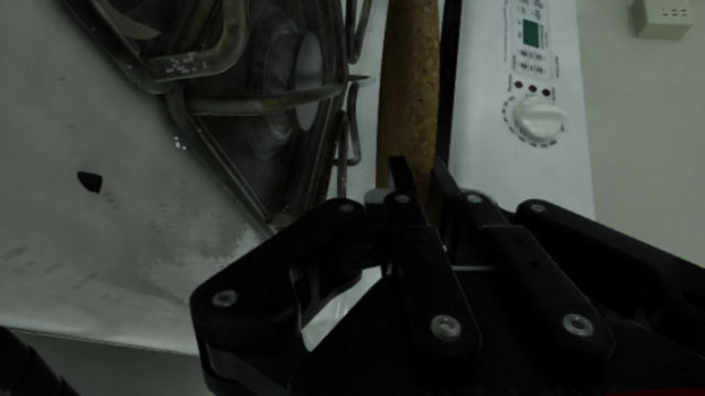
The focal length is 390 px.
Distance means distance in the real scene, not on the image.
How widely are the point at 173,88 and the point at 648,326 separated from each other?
155 millimetres

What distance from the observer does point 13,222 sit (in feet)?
0.253

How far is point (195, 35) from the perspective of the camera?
0.141 meters

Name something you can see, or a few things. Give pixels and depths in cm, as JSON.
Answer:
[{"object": "oven knob", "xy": [531, 121], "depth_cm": 41.2}, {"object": "grate", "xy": [282, 102], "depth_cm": 14.9}]

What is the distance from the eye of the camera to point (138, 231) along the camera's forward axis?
0.124m

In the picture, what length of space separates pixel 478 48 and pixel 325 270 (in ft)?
1.368

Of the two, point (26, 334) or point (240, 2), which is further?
point (26, 334)

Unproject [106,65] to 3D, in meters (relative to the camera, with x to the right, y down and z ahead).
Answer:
(-0.071, -0.039, 0.112)

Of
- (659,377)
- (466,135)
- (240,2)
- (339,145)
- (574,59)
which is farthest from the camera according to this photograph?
(574,59)

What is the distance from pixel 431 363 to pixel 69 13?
0.393 feet

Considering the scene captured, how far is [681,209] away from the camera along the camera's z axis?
1.985 ft

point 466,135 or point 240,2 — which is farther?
point 466,135

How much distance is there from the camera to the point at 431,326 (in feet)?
0.234

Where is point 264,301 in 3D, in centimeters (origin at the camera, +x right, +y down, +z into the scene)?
(-1.9, 2.3, 8.4)

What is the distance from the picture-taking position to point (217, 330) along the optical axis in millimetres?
79

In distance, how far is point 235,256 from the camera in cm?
21.0

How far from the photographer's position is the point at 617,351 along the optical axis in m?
0.076

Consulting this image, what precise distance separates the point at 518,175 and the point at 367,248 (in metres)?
0.324
